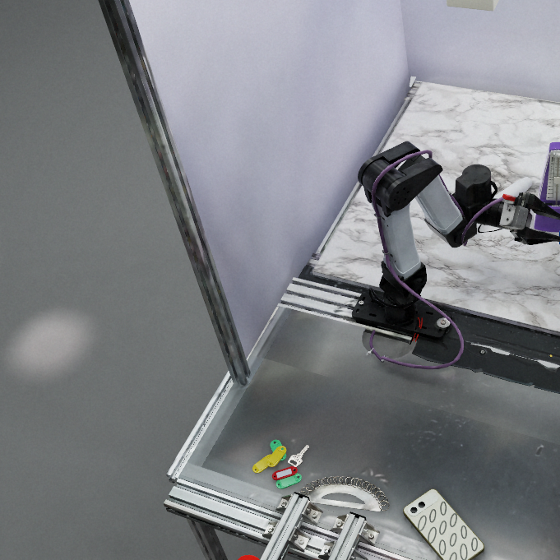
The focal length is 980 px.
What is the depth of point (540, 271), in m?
2.080
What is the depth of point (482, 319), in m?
2.034
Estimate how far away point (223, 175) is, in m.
1.804
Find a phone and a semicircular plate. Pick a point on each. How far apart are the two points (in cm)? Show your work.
Phone: at (433, 529), depth ~ 169.6 cm
Semicircular plate: at (312, 494), depth ~ 178.7 cm
Gap across the image ~ 21.3 cm
Depth gap = 178.7 - 169.6 = 9.1 cm
Straight-line distance = sqrt(gap across the image**2 + depth gap**2) = sqrt(21.3**2 + 9.1**2) = 23.2 cm
